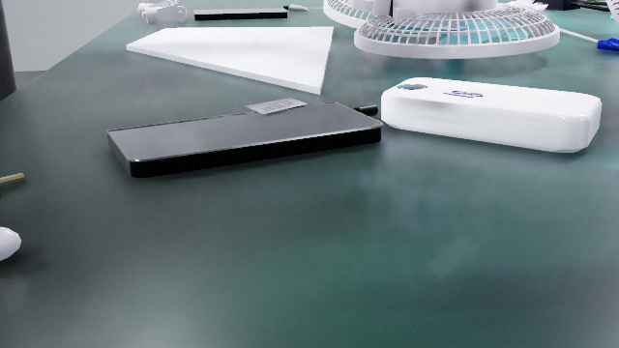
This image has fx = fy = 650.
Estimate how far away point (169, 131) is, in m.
0.402
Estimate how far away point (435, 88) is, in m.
0.446
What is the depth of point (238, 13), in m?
1.130
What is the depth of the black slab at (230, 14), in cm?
111.3
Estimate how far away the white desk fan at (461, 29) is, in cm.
66.0
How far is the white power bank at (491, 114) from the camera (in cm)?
39.7
